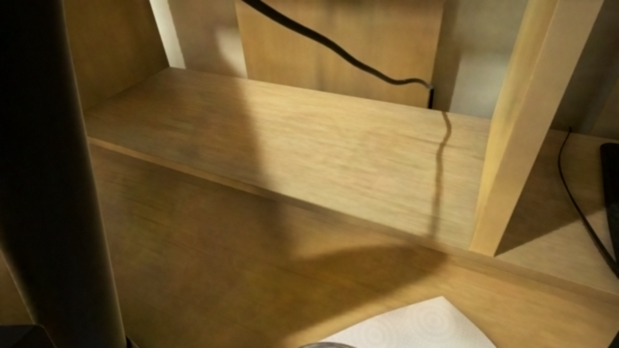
Tell me the distance from the viewpoint to the black cable @ (x=594, y=236).
28.5 cm or so.
Answer this for the image: the surface at (x=157, y=295) closer to the camera than the surface at (x=139, y=215)?
yep
Now determine: the surface at (x=183, y=186) or the surface at (x=77, y=238), which is farther from the camera?
The surface at (x=183, y=186) is further.
closer to camera: the surface at (x=473, y=292) or the surface at (x=431, y=221)?
Going with the surface at (x=473, y=292).
Find the real distance, not the image one, between the surface at (x=77, y=238) and the black cable @ (x=594, y=236).
Close to 35.9 cm.
Does the surface at (x=515, y=210) sit beyond the 50 cm mark from the camera?
nope
How far from the surface at (x=431, y=221) is the surface at (x=515, y=210)?
It's about 8.3 cm.
